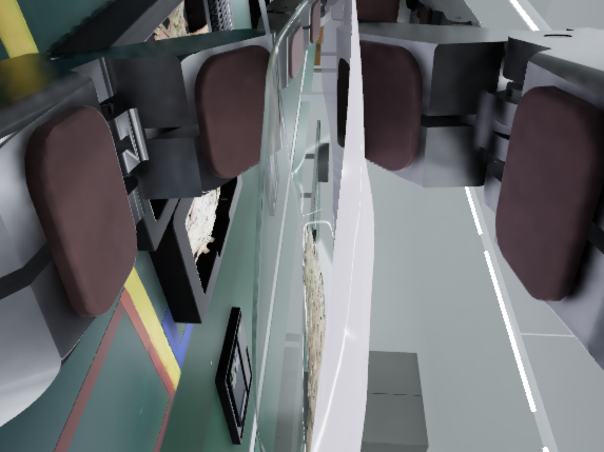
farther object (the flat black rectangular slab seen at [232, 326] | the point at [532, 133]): the flat black rectangular slab seen at [232, 326]
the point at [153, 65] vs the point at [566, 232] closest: the point at [566, 232]
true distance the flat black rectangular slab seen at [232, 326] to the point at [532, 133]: 23.8 inches
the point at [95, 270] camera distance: 2.6 inches
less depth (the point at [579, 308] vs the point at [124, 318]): the point at [579, 308]
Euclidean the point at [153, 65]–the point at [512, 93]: 3.0 inches
